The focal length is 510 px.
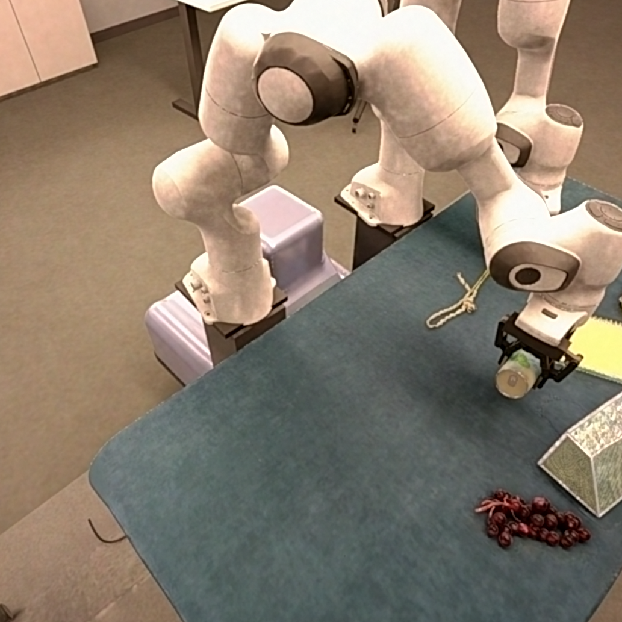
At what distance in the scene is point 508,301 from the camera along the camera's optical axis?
1145mm

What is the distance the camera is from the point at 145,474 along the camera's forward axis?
0.865m

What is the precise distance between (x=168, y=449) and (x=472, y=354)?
2.013ft

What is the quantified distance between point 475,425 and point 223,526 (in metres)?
0.473

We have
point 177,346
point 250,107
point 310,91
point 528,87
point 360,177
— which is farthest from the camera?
point 177,346

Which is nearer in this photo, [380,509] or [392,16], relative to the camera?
[392,16]

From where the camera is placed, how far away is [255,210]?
1.319 m

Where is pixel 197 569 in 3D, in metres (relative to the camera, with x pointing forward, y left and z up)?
(0.765, 0.171, -0.391)

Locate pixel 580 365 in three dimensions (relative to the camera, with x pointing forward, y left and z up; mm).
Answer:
(1018, -516, -104)

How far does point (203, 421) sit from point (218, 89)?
0.567 metres

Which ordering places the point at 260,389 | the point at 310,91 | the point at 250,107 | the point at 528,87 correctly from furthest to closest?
the point at 528,87, the point at 260,389, the point at 250,107, the point at 310,91

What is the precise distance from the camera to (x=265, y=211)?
4.317 feet

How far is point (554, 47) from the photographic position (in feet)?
3.211

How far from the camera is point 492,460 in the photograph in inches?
35.17

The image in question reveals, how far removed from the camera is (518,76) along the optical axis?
105.9 cm

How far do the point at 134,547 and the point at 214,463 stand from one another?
0.177 m

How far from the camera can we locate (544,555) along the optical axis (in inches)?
31.13

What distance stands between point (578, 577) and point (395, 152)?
87.5 cm

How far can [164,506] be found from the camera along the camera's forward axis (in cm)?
82.9

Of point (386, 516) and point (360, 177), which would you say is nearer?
point (386, 516)

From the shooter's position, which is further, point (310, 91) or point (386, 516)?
point (386, 516)

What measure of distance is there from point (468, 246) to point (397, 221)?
18.0 centimetres

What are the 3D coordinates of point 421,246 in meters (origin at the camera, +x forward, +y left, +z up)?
(1.269, -0.268, 0.157)
